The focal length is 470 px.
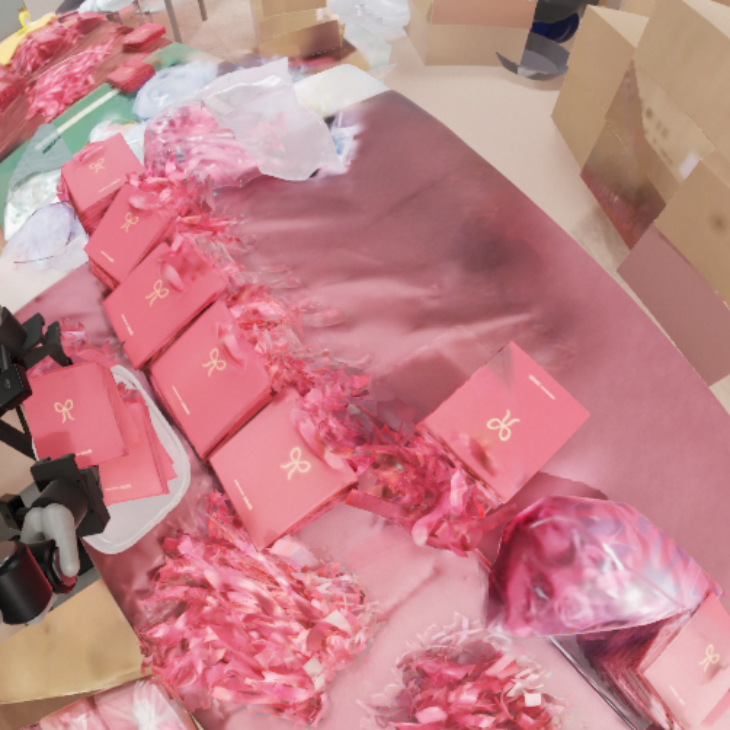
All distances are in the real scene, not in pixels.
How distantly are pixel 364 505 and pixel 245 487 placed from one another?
144mm

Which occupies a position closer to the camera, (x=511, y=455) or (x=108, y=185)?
(x=511, y=455)

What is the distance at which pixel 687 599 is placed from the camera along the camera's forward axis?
0.45m

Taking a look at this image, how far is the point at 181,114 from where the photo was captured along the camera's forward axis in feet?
2.52

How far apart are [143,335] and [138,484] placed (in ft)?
0.68

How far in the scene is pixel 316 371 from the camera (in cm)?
60.0

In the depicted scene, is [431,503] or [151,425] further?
[151,425]

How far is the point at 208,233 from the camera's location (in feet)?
2.27

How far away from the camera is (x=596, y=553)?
0.47 meters

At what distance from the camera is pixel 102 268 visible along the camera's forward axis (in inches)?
27.02

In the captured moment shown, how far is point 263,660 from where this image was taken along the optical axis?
0.47m

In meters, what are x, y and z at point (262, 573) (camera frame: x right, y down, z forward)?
(-0.129, 0.260, 0.541)

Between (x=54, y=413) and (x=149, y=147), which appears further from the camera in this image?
(x=149, y=147)

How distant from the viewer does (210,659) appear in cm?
49.3

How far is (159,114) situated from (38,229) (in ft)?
1.07

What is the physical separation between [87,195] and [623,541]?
0.99m

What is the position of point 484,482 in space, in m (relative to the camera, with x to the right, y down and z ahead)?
(0.133, 0.129, 0.500)
